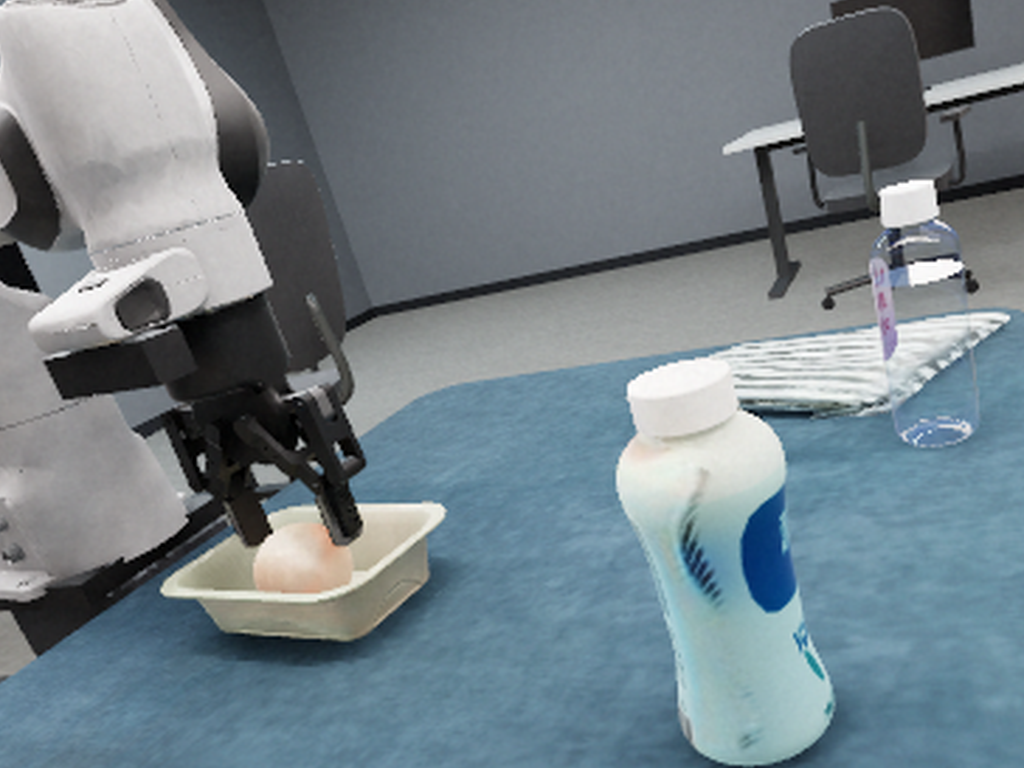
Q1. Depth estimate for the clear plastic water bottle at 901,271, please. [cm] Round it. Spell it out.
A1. Fifty-eight centimetres.

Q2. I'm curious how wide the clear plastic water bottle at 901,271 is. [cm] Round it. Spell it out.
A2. Six centimetres.

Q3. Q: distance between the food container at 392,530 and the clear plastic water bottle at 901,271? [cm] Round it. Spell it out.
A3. Thirty-nine centimetres.

